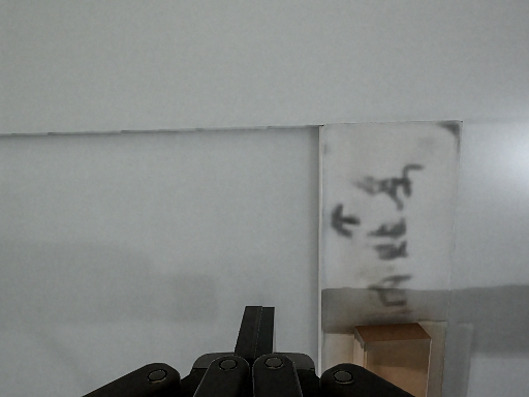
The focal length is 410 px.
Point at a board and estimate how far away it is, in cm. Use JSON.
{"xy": [365, 322], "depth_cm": 18.5}
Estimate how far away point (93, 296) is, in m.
0.177
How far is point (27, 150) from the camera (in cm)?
16.2
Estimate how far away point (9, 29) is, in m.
0.148
